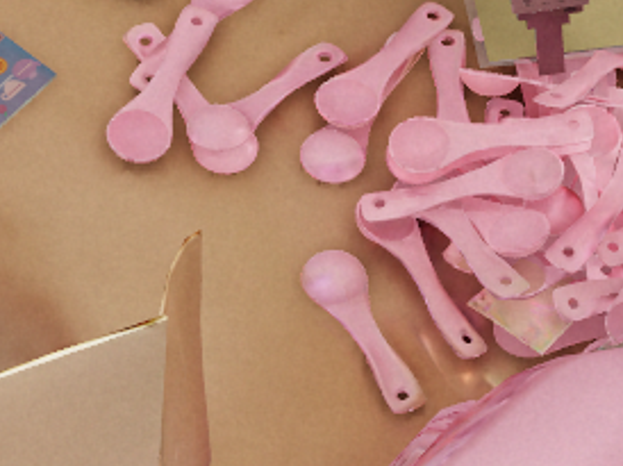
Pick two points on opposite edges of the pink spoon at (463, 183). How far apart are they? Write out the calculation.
Real span ≈ 11.4 cm
Opposite edges: (362, 198), (563, 169)
Span in the image = √((563 - 362)² + (198 - 169)²) = 203 px
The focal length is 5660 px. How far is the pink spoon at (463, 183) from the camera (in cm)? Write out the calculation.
Distance from the camera = focal length · real span / span in the image = 5660 · 11.4 / 203 = 317.9 cm
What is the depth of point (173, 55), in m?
3.251
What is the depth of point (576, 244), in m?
3.143
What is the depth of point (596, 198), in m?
3.167
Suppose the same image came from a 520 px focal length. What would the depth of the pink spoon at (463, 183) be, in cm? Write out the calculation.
Distance from the camera = focal length · real span / span in the image = 520 · 11.4 / 203 = 29.2 cm
